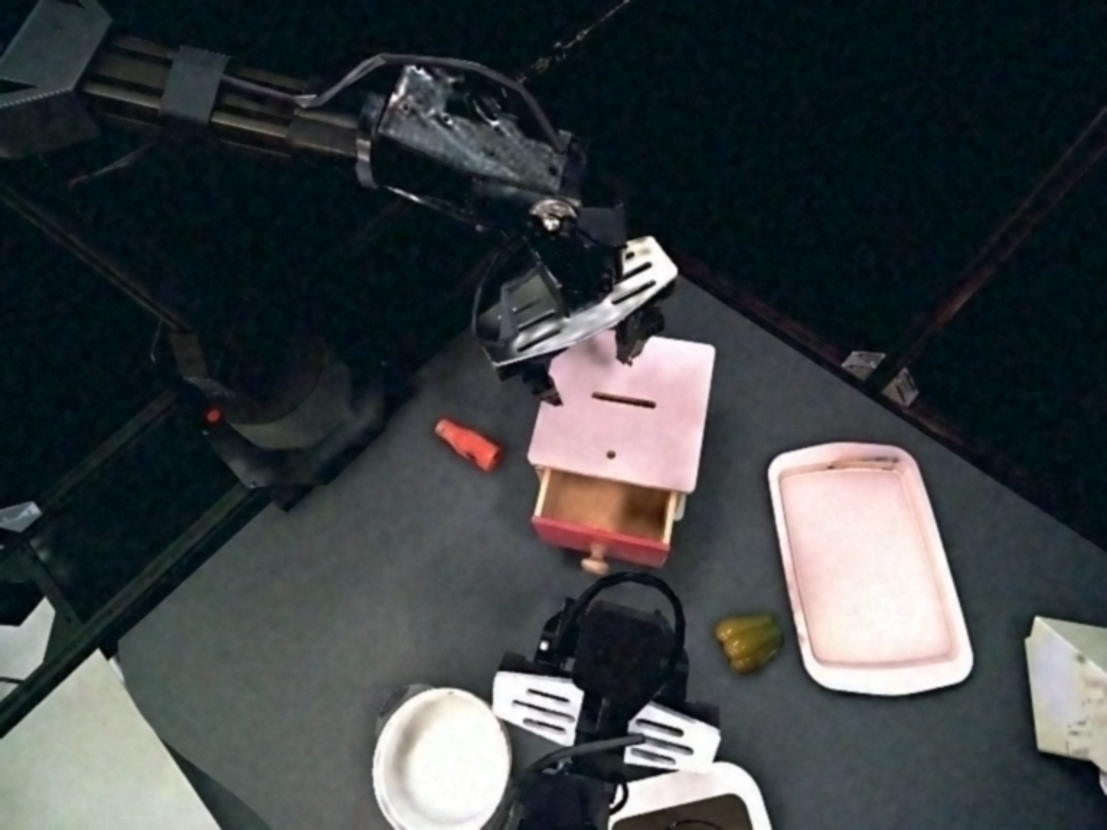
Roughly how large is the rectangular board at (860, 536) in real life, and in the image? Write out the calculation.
Actual size: about 23.4 cm
Edge pixels: (839, 442), (895, 694)
Size in pixels = sqrt((895 - 839)^2 + (694 - 442)^2) = 258 px
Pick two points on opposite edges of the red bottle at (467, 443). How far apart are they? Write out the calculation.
Actual size: about 7.8 cm
Edge pixels: (437, 425), (498, 462)
Size in pixels = sqrt((498 - 437)^2 + (462 - 425)^2) = 71 px
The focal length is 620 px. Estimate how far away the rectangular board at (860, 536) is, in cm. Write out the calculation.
Depth = focal length * actual size / size in pixels = 620 * 23.4 / 258 = 56.2 cm
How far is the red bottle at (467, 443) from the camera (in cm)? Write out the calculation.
Depth = focal length * actual size / size in pixels = 620 * 7.8 / 71 = 68.1 cm
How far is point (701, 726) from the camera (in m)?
0.387
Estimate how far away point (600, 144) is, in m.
0.709
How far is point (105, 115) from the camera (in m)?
0.307
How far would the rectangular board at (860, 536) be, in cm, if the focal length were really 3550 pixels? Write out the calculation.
Depth = focal length * actual size / size in pixels = 3550 * 23.4 / 258 = 322.0 cm
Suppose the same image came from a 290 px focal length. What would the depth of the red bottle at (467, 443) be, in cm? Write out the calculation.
Depth = focal length * actual size / size in pixels = 290 * 7.8 / 71 = 31.9 cm
